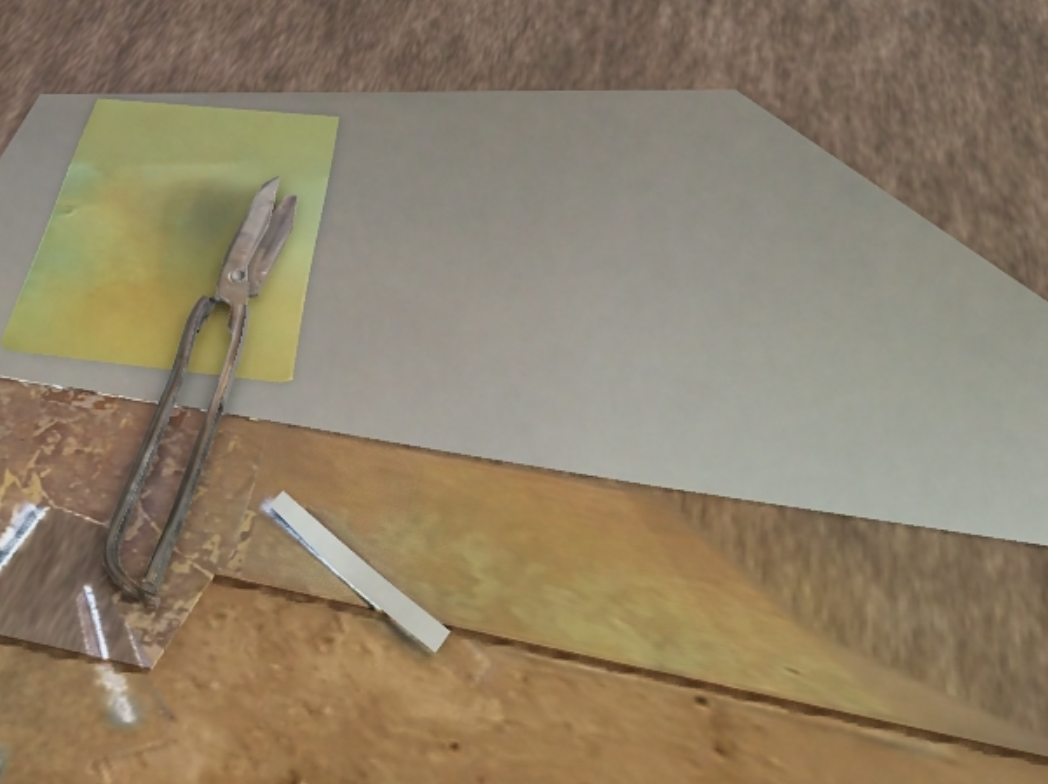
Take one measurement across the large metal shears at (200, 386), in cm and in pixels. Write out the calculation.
True size ≈ 5.8 cm
Edge pixels: (169, 375), (228, 396)
Apparent size = √((228 − 169)² + (396 − 375)²) = 63 px
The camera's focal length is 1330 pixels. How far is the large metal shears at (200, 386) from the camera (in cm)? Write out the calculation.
Depth = focal length × true size / apparent size = 1330 × 5.8 / 63 = 122.4 cm
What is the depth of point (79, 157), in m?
1.41
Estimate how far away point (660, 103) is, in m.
1.54
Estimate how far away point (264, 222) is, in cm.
134.2
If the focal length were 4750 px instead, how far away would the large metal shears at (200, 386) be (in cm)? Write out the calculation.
Depth = focal length × true size / apparent size = 4750 × 5.8 / 63 = 437.3 cm
